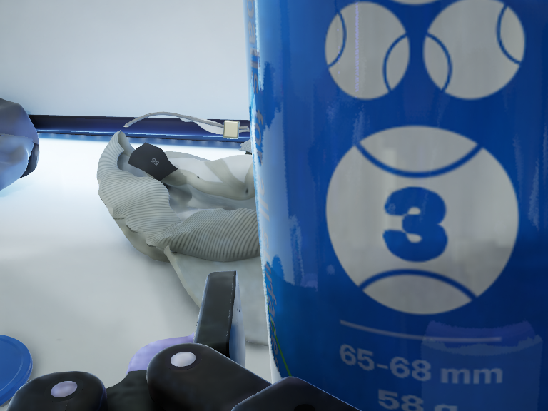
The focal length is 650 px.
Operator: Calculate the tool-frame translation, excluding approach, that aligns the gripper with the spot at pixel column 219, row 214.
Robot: left by 6.8 centimetres, down by 6.0 centimetres
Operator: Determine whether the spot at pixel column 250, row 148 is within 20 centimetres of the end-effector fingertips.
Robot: no
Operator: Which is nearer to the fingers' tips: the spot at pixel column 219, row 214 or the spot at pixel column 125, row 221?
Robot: the spot at pixel column 219, row 214
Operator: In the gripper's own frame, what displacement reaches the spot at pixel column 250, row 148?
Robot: left by 5.3 centimetres, down by 4.8 centimetres, forward by 36.1 centimetres
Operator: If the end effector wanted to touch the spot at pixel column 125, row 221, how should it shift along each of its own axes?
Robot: left by 13.3 centimetres, down by 7.4 centimetres, forward by 25.8 centimetres
